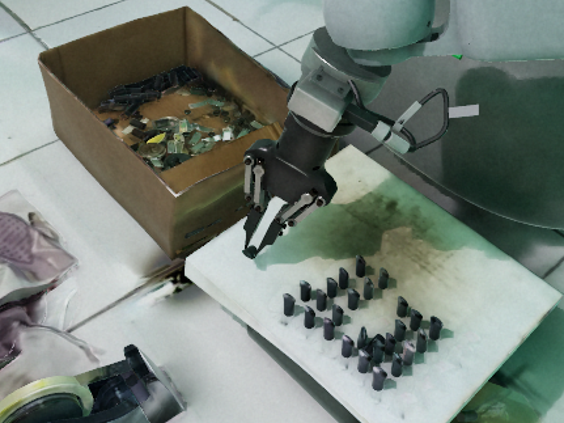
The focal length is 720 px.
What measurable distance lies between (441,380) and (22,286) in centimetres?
47.6

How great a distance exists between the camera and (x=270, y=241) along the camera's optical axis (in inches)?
28.79

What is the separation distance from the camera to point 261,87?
1099mm

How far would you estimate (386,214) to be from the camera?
0.812m

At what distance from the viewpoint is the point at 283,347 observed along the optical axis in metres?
0.709

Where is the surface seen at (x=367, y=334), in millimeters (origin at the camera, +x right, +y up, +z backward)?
(80, -110, -687)

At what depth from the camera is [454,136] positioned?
0.862m

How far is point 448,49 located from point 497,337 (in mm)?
295

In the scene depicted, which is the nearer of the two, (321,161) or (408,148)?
(408,148)

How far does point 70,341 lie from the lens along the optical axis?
846 mm

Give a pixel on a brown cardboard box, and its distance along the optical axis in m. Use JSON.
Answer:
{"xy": [237, 73], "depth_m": 1.125}

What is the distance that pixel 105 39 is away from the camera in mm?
1075

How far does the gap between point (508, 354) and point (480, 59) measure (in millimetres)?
292

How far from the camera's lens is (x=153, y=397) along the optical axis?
2.470ft

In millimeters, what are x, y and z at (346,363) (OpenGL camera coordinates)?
(61, -136, -691)

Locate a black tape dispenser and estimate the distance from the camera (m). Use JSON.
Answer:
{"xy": [140, 398], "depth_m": 0.752}

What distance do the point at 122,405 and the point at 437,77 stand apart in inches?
19.27
